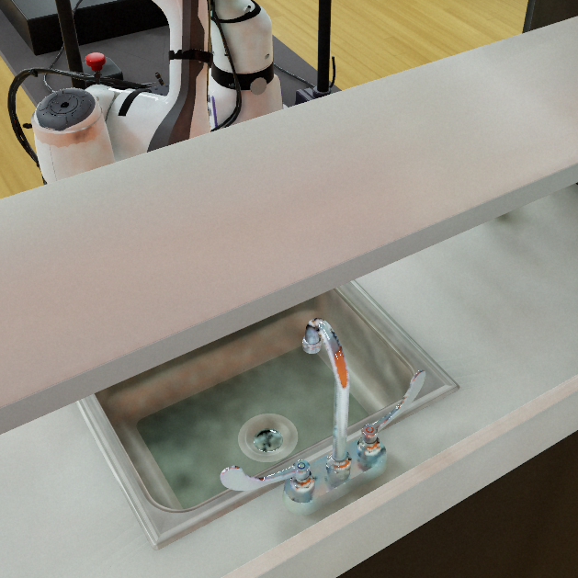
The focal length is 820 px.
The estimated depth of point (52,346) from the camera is 57cm.
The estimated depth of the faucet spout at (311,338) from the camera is 99cm.
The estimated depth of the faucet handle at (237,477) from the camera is 97cm.
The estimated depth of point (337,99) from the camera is 79cm.
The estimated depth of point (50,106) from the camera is 94cm.
